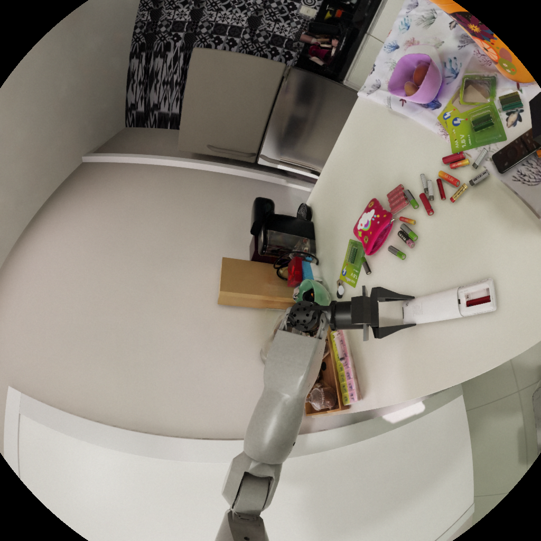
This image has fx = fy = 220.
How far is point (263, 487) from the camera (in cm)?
30.8
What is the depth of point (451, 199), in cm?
29.0
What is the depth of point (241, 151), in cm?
125.7
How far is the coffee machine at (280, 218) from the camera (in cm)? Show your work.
Physical size ≈ 24.9 cm
Edge pixels: (250, 219), (312, 217)
Size in the image = √((312 − 250)² + (219 − 217)²) = 62 px
Depth = focal length × physical size / size in the image = 220 × 24.9 / 62 = 88.4 cm
